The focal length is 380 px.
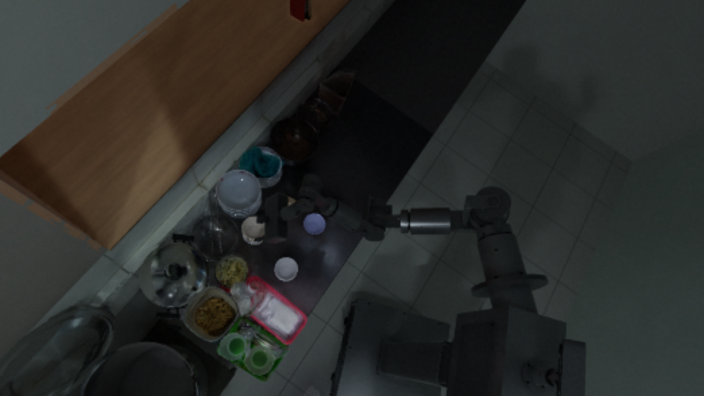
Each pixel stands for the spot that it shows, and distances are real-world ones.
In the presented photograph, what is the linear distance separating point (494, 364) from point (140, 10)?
1.16 meters

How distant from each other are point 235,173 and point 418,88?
108.3 centimetres

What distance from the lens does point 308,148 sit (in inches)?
67.90

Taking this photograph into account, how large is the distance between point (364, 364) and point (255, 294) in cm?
81.3

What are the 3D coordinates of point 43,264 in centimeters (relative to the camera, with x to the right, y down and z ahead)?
(-76.6, 16.8, 89.1)

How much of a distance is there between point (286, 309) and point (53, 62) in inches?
44.05

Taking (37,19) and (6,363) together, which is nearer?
(37,19)

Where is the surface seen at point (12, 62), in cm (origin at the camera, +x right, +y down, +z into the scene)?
(-51.0, -20.2, 55.9)

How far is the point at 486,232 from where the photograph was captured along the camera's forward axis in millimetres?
1249

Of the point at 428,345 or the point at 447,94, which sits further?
the point at 447,94

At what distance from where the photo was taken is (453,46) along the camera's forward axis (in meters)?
2.23

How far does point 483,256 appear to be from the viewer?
4.050ft

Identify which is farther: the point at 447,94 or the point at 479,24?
the point at 479,24

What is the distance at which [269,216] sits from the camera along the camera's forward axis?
1348 millimetres

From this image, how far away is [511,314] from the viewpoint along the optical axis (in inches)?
41.05

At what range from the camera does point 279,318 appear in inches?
57.76

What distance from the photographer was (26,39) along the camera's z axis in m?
0.56
